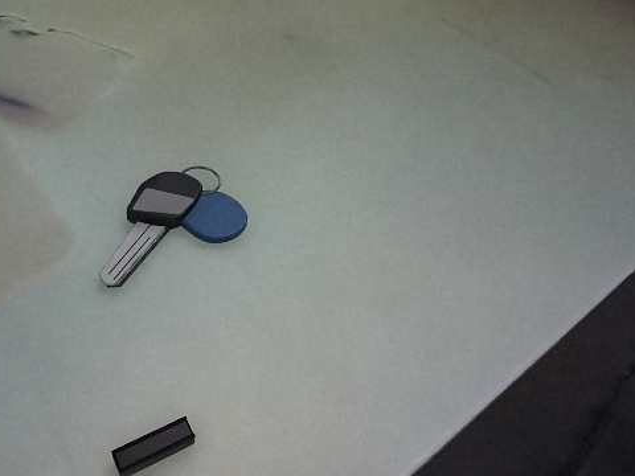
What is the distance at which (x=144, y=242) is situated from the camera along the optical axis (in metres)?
0.251

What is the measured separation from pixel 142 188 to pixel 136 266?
0.047m

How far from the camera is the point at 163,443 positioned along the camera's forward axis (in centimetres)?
18.8

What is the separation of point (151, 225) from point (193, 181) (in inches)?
1.38

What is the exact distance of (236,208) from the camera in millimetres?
277

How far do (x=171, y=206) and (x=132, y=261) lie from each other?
36mm

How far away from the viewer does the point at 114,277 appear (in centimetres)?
23.5

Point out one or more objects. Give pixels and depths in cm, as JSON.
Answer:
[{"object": "key", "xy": [200, 210], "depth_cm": 27.1}]

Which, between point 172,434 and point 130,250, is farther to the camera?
point 130,250

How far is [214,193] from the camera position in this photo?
282mm

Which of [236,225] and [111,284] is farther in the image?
[236,225]

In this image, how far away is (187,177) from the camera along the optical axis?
0.281 m

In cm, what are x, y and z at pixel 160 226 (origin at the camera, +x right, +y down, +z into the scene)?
(-7.7, -0.6, 26.0)

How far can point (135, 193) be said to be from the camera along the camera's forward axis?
10.50 inches

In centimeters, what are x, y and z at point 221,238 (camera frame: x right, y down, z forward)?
(-4.8, 0.0, 26.2)

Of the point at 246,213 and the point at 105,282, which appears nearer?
the point at 105,282

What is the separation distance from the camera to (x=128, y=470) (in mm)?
180
